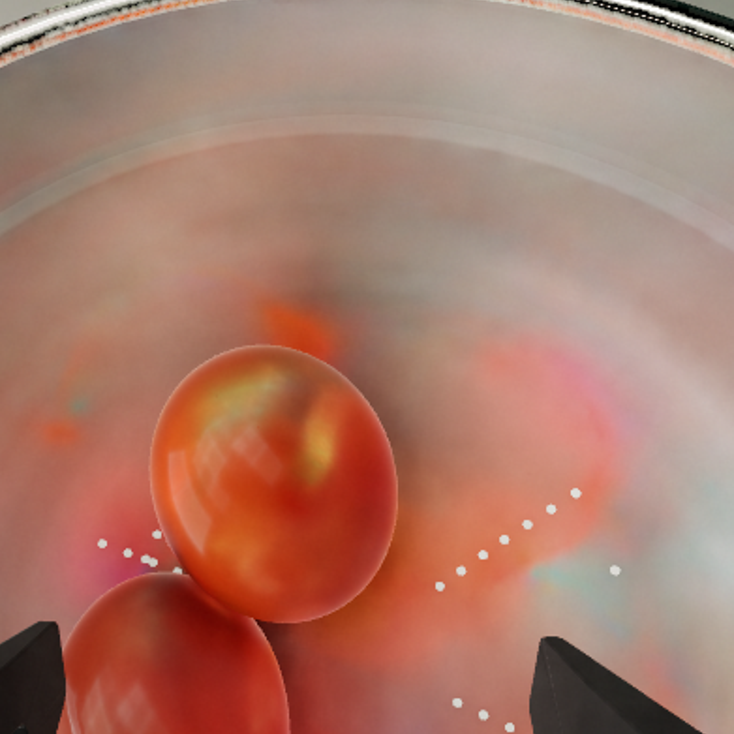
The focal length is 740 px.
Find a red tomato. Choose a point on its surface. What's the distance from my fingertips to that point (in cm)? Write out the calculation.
Where the fingertips would meet: pixel (297, 662), depth ≈ 11.2 cm
Red tomato: pixel (306, 534), depth ≈ 14.5 cm
Ahead = object depth - fingertip depth = 14.5 - 11.2 = 3.3 cm
Right of the fingertips ≈ 0.2 cm
Down from the fingertips ≈ -1.3 cm
Distance = √(ahead² + right² + down²) = √(3.3² + 0.2² + (-1.3)²) = 3.6 cm
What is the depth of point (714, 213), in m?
0.112
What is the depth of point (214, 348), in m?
0.194
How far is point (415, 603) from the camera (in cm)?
19.5
